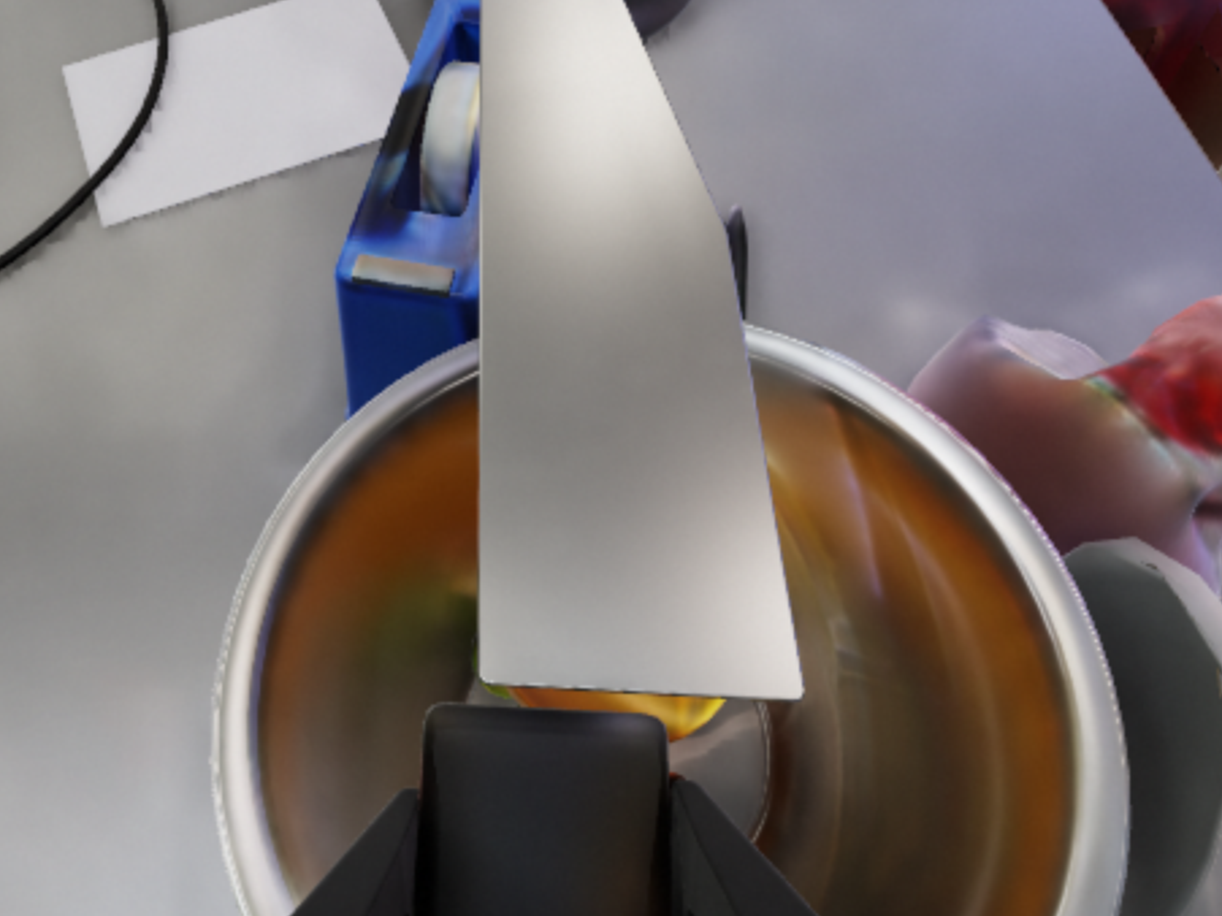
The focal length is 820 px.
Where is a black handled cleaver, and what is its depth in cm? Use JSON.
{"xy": [586, 402], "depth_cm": 13.3}
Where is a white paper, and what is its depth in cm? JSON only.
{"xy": [304, 101], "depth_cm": 37.8}
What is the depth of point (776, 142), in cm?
36.0
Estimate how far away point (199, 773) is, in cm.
26.3
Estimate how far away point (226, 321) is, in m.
0.333
